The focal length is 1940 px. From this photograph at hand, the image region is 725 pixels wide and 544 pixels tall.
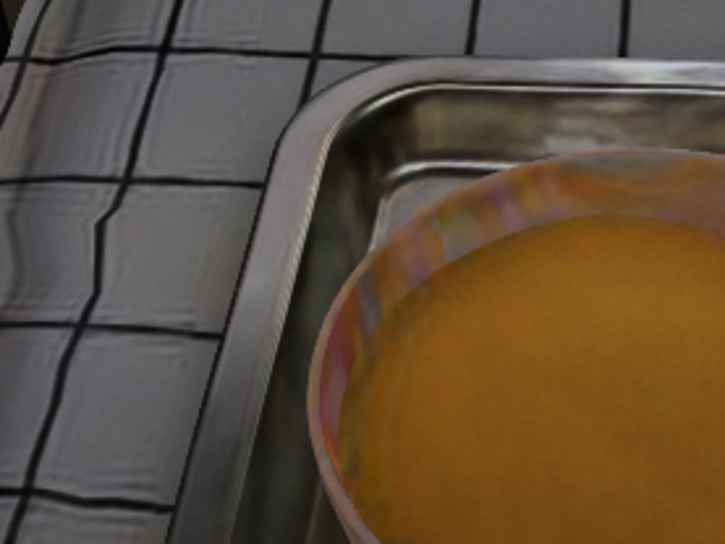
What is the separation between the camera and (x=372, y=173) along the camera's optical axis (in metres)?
0.45

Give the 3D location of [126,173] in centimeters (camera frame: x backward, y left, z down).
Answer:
(-46.5, 5.6, -2.3)

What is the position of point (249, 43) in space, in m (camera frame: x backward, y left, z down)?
(-0.495, 0.028, -0.058)

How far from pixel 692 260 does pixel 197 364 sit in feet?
0.37

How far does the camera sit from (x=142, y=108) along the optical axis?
0.48 meters

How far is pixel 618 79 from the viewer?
0.45m

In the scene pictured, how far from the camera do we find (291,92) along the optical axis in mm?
480

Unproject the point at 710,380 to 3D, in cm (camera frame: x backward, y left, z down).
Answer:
(-35.3, -6.3, 2.0)

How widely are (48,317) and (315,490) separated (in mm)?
81

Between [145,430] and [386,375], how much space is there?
74mm

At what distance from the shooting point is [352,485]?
0.34 metres

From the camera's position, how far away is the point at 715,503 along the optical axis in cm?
33.3

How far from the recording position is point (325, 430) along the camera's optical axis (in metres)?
0.33

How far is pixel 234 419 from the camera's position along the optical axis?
15.16 inches

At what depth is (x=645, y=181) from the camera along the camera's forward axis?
0.37 meters
